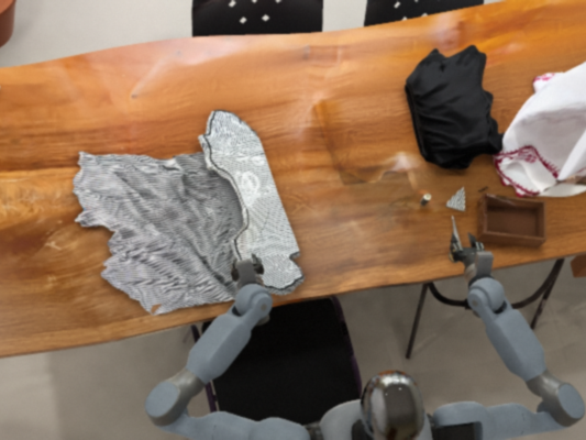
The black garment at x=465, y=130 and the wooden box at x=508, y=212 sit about 0.30 meters from each other.
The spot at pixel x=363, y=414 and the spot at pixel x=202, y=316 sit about 0.89 meters from each other.
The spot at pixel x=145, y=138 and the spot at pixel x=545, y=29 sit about 1.43 meters from each other.
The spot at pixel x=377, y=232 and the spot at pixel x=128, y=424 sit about 1.17 meters from each other.
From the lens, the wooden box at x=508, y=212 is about 3.44 meters away.
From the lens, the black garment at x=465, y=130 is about 3.41 meters away.
